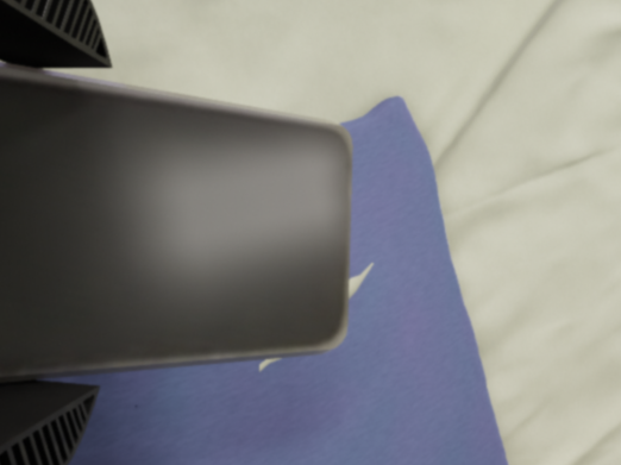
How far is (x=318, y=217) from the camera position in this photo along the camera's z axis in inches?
8.29

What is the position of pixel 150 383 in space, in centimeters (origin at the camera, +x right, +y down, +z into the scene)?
(-7.5, 7.1, 29.4)

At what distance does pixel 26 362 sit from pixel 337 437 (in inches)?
8.74

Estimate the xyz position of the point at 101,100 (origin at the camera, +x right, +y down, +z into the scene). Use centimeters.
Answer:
(-5.7, -3.6, 17.1)

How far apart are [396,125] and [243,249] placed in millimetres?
215

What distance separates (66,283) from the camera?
16.8cm

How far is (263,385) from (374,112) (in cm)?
17.6

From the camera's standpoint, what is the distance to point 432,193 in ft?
1.295

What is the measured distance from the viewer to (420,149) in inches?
15.43

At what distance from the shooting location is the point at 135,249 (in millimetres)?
177

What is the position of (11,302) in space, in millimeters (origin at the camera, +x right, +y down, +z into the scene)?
(-76, 18, 160)

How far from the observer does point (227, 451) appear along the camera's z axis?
0.311 meters

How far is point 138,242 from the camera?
0.178m

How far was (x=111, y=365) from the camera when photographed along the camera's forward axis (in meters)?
0.175

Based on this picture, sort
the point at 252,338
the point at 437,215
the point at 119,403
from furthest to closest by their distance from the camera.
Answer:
the point at 437,215
the point at 119,403
the point at 252,338

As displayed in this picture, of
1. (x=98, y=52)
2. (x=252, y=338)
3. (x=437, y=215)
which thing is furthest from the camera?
(x=437, y=215)

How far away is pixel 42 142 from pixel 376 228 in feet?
0.771

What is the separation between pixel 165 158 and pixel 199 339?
55mm

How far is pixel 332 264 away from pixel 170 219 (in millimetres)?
60

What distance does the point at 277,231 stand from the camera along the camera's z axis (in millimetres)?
202

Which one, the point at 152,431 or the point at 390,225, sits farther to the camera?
the point at 390,225

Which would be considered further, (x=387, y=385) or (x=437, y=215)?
(x=437, y=215)

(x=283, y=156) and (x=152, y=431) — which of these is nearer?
(x=283, y=156)
